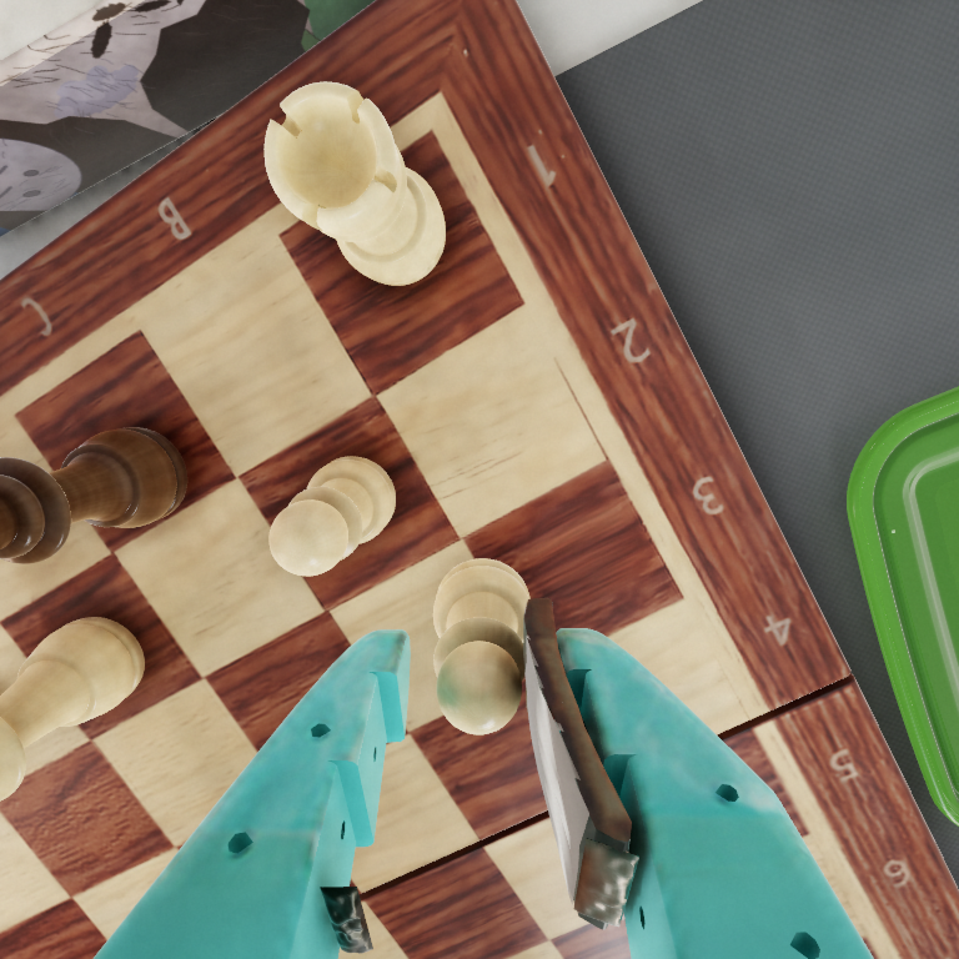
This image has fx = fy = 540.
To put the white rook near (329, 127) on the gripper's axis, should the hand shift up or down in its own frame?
It's up in the gripper's frame.
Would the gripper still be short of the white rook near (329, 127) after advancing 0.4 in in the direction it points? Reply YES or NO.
YES
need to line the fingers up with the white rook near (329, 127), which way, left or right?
Going by the photo, left.
